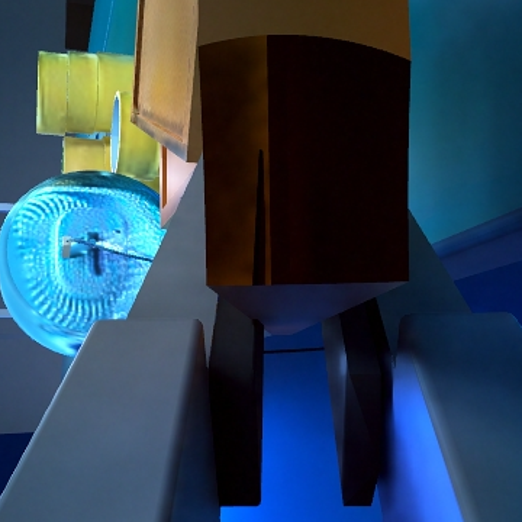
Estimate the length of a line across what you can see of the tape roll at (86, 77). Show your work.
Actual size ≈ 8.3 cm
Edge pixels: (80, 133), (83, 52)
Size in the image = sqrt((83 - 80)^2 + (133 - 52)^2) = 81 px
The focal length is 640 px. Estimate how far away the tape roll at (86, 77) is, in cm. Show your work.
Depth = focal length * actual size / size in the image = 640 * 8.3 / 81 = 65.6 cm
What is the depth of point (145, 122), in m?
0.475
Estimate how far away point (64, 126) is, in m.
0.671
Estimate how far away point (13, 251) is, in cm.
52.2
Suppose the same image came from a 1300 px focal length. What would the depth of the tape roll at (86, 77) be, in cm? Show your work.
Depth = focal length * actual size / size in the image = 1300 * 8.3 / 81 = 133.2 cm
